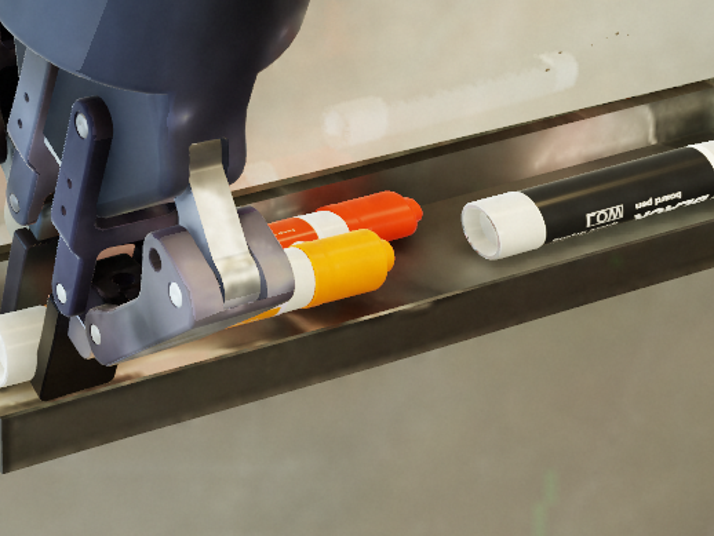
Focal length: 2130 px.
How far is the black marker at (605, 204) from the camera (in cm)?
64.7
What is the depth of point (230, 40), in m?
0.436
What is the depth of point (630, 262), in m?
0.610
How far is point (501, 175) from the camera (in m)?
0.672
